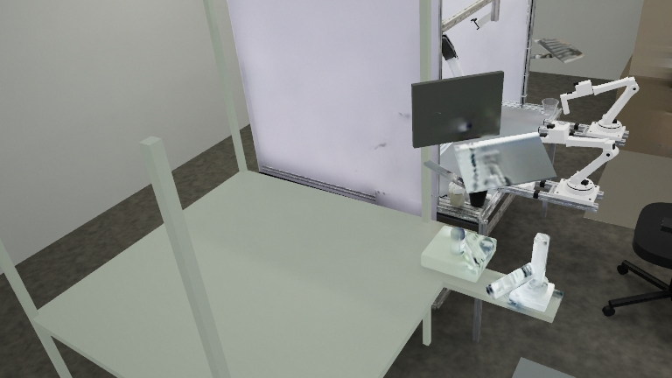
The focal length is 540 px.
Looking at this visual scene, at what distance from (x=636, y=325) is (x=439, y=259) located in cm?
137.5

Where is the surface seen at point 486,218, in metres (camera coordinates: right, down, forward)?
(0.647, 0.126, 2.324)

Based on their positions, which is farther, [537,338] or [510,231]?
[510,231]

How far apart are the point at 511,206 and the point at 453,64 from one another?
3.724 feet

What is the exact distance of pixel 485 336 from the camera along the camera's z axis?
2713 millimetres

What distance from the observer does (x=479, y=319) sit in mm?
2603

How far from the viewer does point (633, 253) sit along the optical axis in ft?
10.300

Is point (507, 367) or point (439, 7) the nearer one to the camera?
point (439, 7)

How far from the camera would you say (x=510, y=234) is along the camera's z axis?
3.391 metres

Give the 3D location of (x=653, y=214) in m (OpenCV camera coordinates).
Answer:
(1.561, 0.127, 2.652)

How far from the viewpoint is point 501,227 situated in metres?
3.469

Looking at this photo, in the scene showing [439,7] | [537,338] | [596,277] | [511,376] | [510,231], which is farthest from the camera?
[510,231]

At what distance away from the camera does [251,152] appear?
470.2cm

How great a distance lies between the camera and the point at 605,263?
3.086 meters

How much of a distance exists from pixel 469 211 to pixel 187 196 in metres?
2.509

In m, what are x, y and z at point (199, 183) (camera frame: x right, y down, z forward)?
(-1.099, -0.046, 4.324)

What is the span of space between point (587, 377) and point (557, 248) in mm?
954

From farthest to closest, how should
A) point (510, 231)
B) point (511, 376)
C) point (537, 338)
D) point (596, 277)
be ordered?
point (510, 231), point (596, 277), point (537, 338), point (511, 376)

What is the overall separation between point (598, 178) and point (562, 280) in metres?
1.190

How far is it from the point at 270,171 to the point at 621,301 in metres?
1.918

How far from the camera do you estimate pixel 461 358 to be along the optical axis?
261.1cm

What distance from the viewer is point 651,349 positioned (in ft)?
8.375
